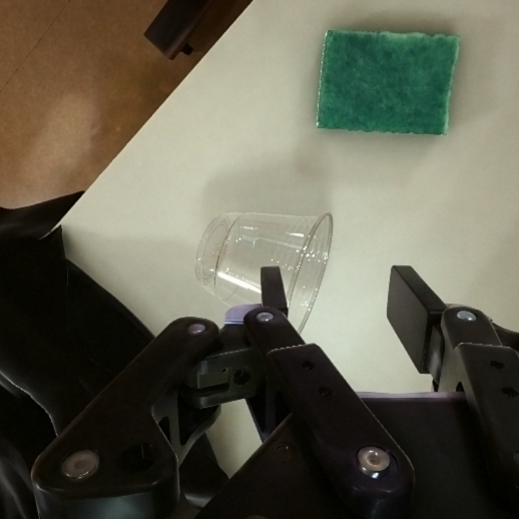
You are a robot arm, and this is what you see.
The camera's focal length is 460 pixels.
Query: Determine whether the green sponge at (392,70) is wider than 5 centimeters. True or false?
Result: True.
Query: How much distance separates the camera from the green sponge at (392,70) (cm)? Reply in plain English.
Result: Relative to the camera, the green sponge at (392,70) sits at a depth of 28.5 centimeters.
